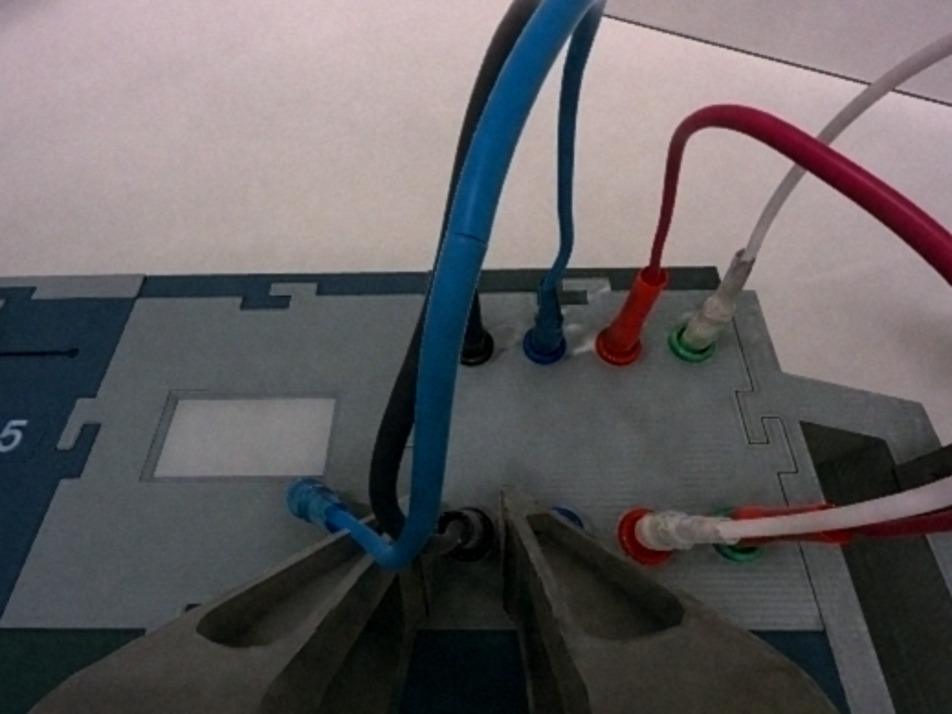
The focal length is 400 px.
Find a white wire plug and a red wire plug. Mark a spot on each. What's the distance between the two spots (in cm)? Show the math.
White wire plug: pixel (730, 281), depth: about 10.0 cm
Red wire plug: pixel (628, 325), depth: about 11.1 cm
Gap in the image plane: about 2.4 cm
Depth gap = 11.1 - 10.0 = 1.1 cm
Distance = sqrt(gap in the image plane^2 + depth gap^2) = sqrt(2.4^2 + 1.1^2) = 2.6 cm
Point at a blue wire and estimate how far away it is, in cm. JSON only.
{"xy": [446, 314], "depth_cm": 2.7}
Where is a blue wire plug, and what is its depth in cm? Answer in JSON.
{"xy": [545, 338], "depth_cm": 11.4}
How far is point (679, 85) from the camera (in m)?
0.318
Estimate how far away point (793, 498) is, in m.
0.106
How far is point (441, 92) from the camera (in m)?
0.323
